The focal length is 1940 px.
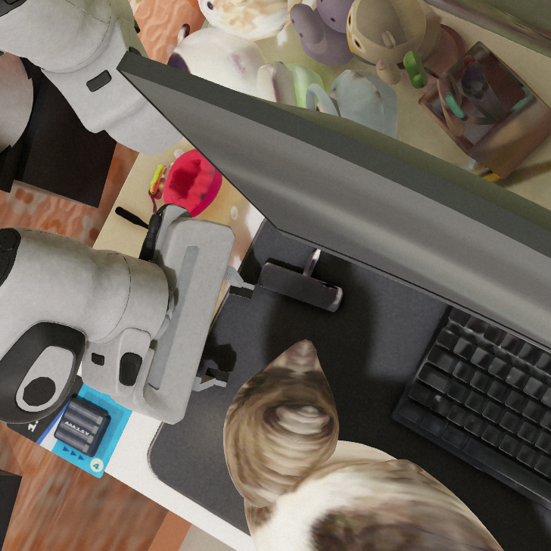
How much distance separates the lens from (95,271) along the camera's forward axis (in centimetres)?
177.4

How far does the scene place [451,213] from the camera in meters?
1.35

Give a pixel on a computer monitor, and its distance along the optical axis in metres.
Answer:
(446,230), 1.419 metres

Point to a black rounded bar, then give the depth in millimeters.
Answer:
(319, 294), 1917 millimeters

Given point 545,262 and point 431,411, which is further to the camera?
point 431,411

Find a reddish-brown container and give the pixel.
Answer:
(502, 135)

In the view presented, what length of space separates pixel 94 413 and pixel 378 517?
1.269 ft

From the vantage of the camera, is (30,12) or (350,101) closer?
(30,12)

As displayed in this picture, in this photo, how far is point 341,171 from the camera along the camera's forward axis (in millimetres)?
1410

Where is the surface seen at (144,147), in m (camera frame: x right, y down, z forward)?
(-0.110, -0.107, 1.627)

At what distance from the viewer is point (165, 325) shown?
6.039ft

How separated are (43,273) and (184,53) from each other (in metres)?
0.30

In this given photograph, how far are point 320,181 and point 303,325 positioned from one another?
0.46 metres

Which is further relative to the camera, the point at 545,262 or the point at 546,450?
the point at 546,450

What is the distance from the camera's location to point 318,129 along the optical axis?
1.36 m

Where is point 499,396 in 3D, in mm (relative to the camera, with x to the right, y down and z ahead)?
(210, 114, 1819)

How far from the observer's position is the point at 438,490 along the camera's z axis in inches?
69.16

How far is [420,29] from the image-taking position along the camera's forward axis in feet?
5.68

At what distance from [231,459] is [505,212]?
0.55 m

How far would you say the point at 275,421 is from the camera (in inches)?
68.38
